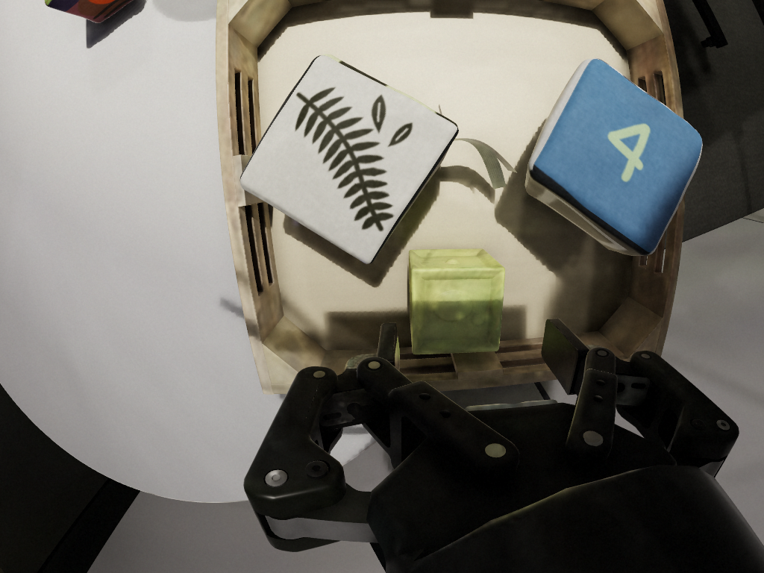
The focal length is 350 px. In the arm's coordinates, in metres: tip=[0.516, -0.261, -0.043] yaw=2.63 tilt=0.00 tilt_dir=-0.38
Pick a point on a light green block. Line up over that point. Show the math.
Light green block: at (440, 282)
Going straight down, the gripper lands at: (459, 311)
Gap right in the image ≈ -0.012 m
Gap up in the image ≈ 0.017 m
Image right, in the arm's axes = (cos(yaw), sin(yaw)) = (cos(2.63), sin(2.63)) = (-0.872, 0.490)
Image up, in the arm's axes = (-sin(yaw), cos(yaw)) = (-0.490, -0.872)
Move = gap right * image right + gap up * image up = -0.012 * (-0.872, 0.490) + 0.017 * (-0.490, -0.872) = (0.002, -0.021) m
Target = tip + move = (0.516, -0.261) + (0.002, -0.021) = (0.518, -0.282) m
Length of the move = sqrt(0.002^2 + (-0.021)^2) = 0.021 m
Lined up already (within 0.02 m)? 0.021 >= 0.02, so no
